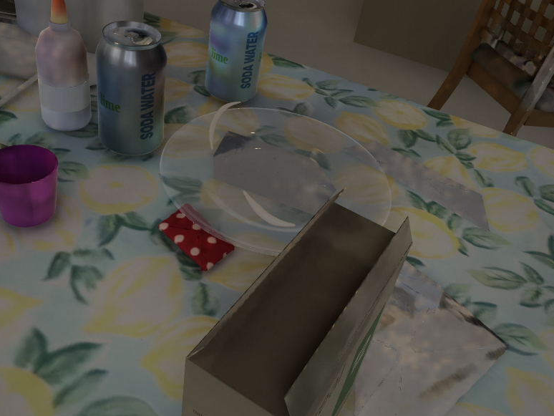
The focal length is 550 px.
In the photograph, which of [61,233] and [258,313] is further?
[61,233]

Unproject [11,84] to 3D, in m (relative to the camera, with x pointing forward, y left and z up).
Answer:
(0.637, 0.301, 0.140)

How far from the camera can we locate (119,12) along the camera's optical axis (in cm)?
63.5

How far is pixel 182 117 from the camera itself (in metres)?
0.646

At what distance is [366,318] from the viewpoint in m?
0.267

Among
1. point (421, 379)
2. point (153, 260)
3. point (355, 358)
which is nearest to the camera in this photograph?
point (355, 358)

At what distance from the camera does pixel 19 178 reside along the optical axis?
0.492 metres

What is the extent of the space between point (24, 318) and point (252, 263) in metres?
0.181

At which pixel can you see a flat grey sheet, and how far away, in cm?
(438, 185), 62.2 cm

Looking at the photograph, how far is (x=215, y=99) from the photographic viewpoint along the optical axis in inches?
27.13

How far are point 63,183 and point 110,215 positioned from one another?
0.062m

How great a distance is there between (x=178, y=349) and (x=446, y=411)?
0.203 metres

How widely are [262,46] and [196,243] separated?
285 mm

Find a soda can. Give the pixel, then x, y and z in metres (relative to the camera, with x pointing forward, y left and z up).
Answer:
(133, 112), at (0.532, 0.137, 0.092)

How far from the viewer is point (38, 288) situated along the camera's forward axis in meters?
0.434

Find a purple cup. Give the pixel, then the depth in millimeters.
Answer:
(29, 171), 491 millimeters

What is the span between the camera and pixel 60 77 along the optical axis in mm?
545

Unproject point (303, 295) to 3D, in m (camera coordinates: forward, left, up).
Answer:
(0.265, -0.013, -0.042)

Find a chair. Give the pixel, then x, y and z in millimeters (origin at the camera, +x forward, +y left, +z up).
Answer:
(510, 73), at (1626, -712, 410)

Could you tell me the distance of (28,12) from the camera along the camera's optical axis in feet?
2.004

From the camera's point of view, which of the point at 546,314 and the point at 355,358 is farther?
the point at 546,314

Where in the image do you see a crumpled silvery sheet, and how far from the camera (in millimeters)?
[393,384], 414 millimeters

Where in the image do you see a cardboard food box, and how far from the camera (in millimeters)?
[265,359], 235 millimeters
